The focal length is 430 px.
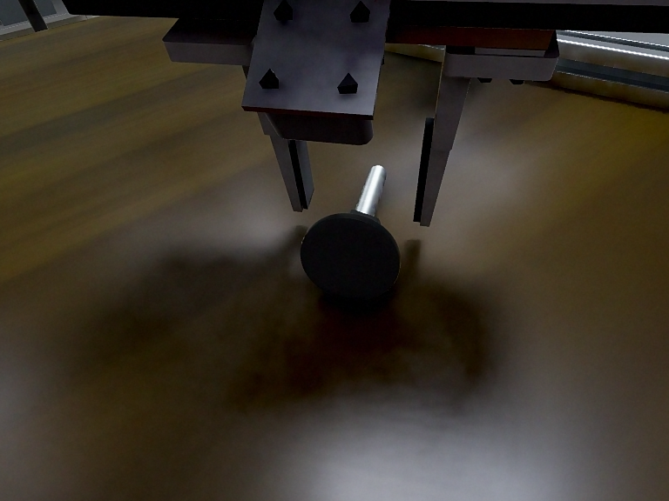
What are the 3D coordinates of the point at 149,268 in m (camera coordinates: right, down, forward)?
(-0.085, 0.008, 0.194)

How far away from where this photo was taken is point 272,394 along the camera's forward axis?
15.0cm

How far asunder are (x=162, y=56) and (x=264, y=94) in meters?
0.335

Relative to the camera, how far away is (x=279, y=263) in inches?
7.58

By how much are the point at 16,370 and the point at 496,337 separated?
0.182 m

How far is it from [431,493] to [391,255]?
7.8cm

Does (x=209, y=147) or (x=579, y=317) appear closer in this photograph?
(x=579, y=317)

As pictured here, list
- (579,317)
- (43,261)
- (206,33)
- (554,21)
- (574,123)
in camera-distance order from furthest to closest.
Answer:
(574,123)
(43,261)
(579,317)
(206,33)
(554,21)

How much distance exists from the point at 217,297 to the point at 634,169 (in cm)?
22.5

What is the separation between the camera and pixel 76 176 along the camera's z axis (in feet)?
0.809

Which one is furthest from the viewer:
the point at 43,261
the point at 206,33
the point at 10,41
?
the point at 10,41

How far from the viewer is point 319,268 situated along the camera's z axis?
6.68 inches

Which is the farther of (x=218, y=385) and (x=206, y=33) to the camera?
(x=218, y=385)

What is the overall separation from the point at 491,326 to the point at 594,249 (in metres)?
0.068

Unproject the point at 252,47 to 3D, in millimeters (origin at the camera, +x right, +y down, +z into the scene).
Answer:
(-23, -56, 118)

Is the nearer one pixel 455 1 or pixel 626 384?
pixel 455 1

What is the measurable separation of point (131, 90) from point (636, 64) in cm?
34.3

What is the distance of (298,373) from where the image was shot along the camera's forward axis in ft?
0.508

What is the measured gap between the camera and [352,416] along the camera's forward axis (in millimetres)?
143

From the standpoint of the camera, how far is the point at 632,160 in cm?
23.3

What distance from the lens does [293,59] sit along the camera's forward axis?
87 millimetres

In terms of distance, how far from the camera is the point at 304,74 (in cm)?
8.6

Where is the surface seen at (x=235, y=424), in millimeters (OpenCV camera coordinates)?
(-33, 59, 143)
